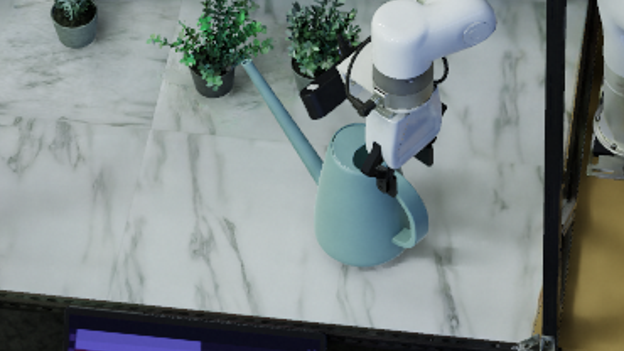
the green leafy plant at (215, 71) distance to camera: 4.80 m
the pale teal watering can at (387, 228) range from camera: 4.59 m
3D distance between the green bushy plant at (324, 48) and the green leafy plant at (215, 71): 0.16 m
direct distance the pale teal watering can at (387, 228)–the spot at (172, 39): 0.53 m
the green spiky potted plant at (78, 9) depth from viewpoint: 4.87 m
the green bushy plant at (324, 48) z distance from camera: 4.77 m
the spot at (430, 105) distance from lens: 4.38 m
